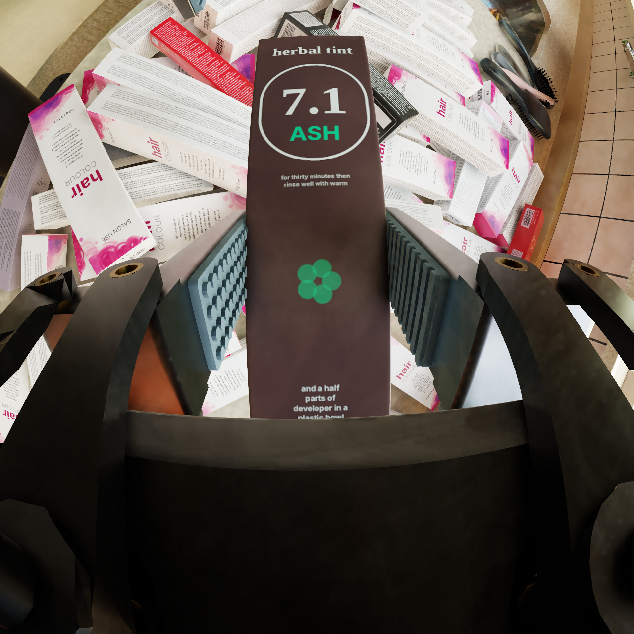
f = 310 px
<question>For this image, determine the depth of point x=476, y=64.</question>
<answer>9.5 in</answer>
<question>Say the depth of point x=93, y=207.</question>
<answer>6.4 in</answer>
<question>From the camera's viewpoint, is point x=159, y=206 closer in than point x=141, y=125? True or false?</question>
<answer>false</answer>
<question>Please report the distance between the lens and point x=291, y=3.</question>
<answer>7.6 in</answer>
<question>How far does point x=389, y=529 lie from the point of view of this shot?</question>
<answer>0.6 in</answer>
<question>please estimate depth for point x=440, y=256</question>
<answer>2.4 in</answer>
